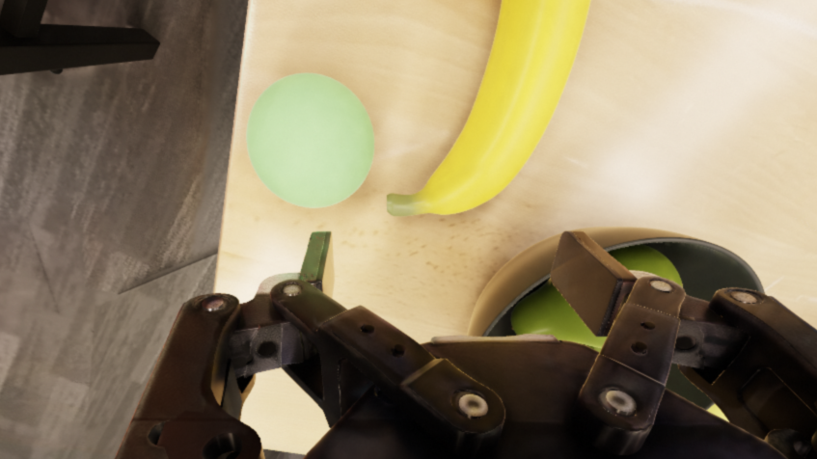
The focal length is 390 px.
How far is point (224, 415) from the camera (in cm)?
7.0
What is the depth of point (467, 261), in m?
0.262
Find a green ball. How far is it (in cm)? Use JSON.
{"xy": [286, 151], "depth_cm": 16.3}
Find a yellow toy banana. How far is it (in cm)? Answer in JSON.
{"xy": [506, 128], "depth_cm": 18.2}
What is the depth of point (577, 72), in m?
0.207
